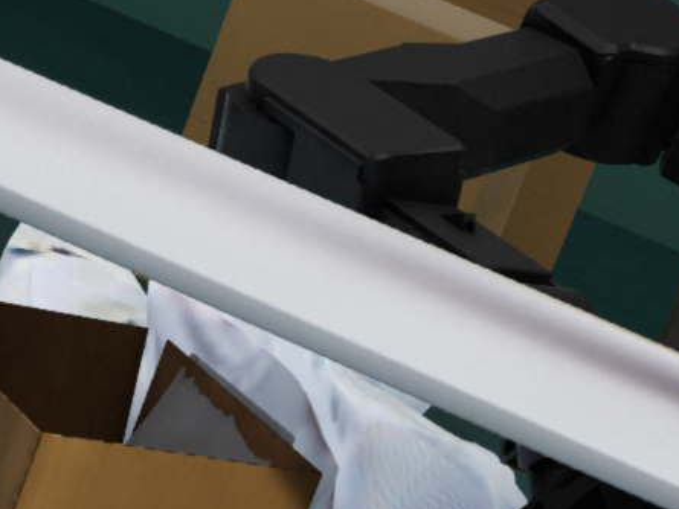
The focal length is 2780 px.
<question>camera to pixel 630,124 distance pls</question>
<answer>approx. 2.12 m</answer>
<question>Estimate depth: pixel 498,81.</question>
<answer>approx. 2.00 m</answer>
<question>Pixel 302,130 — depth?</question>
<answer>approx. 1.81 m</answer>
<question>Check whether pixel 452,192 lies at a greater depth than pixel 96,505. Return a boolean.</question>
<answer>true</answer>
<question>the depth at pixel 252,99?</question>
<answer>approx. 1.86 m</answer>
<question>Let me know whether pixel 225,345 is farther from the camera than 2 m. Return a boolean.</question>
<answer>false</answer>
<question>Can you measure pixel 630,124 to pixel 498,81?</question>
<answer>approx. 0.17 m</answer>
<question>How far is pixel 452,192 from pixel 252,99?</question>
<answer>approx. 0.15 m</answer>
